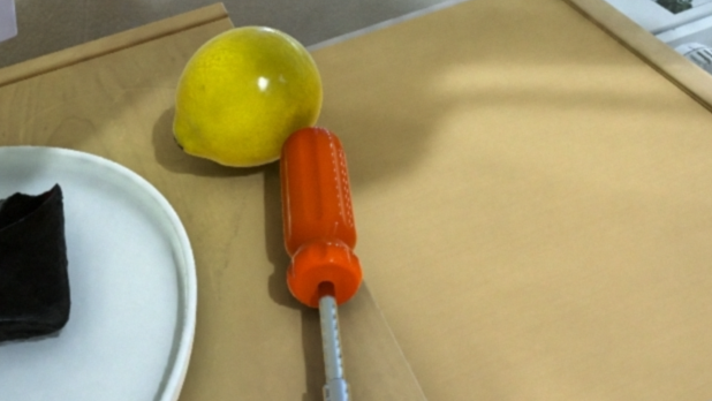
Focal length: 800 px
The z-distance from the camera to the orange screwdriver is 12.8 inches.
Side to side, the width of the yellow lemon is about 2.7 inches.
